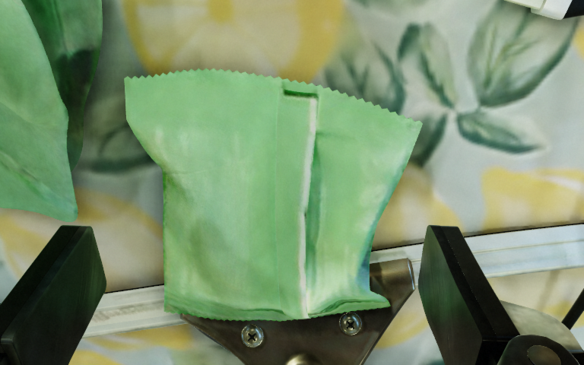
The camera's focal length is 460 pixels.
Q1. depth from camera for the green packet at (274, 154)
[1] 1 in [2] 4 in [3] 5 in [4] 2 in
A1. 3

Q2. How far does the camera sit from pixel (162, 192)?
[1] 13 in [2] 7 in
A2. 2

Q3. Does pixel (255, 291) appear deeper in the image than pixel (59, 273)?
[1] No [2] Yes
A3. 2

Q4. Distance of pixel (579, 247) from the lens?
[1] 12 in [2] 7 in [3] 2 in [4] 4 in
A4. 2

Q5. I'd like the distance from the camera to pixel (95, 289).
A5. 5 in

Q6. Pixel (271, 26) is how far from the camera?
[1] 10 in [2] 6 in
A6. 2

